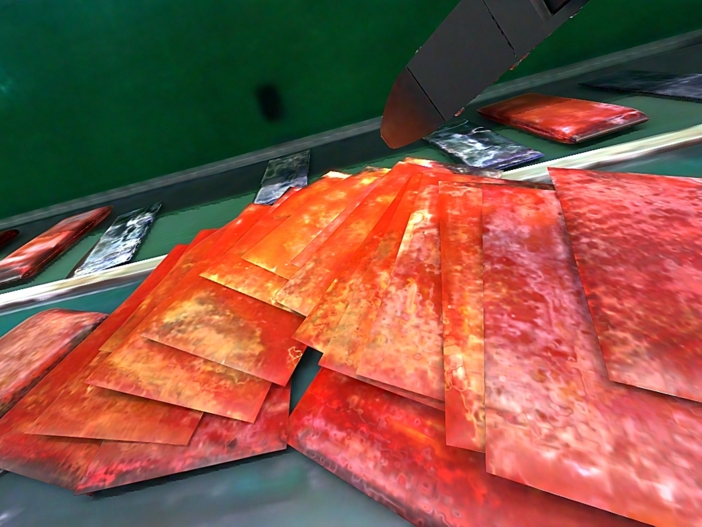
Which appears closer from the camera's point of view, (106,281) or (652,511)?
(652,511)

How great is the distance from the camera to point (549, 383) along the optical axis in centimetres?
12.0

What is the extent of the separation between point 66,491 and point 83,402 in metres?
0.045

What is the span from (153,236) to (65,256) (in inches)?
5.82

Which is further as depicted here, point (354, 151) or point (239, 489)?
point (354, 151)

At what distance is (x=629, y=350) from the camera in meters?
0.123

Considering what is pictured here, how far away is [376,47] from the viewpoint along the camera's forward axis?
52.4 centimetres

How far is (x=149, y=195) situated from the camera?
0.591 meters

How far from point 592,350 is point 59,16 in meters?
0.814

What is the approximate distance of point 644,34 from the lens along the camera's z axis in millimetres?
525

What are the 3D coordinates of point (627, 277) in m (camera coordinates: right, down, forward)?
(0.148, 0.007, 0.152)

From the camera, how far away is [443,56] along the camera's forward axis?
104mm

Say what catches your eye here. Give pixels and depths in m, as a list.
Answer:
- pinkish-red flat rectangle (640, 261): 0.159 m

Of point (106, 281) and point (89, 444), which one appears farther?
point (106, 281)

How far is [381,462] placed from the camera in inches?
5.19

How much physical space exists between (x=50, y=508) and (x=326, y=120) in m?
0.617

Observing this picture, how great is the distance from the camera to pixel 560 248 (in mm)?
181

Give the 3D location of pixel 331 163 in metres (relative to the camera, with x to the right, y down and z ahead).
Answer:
(-0.031, -0.164, 0.477)
